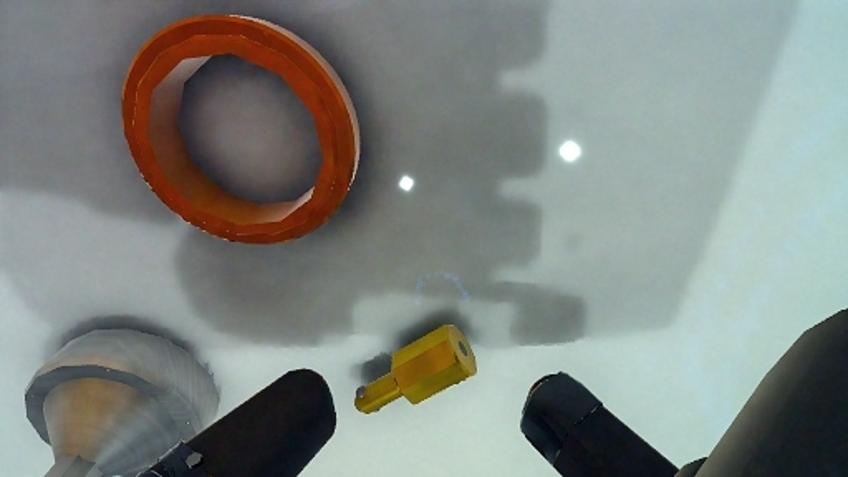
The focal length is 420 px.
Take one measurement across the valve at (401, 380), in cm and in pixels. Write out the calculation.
Real size ≈ 3.5 cm
Edges: (356, 405), (469, 344)
Size in the image = √((469 − 356)² + (405 − 344)²) = 128 px
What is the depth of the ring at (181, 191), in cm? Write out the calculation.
Real size ≈ 4.5 cm
Edges: (124, 130), (359, 130)
Size in the image = 359 − 124 = 235 px
Distance from the camera = focal length × real size ÷ size in the image = 420 × 4.5 ÷ 235 = 8.0 cm
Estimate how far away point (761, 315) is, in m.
0.112
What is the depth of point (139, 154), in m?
0.082
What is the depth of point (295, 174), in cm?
9.5
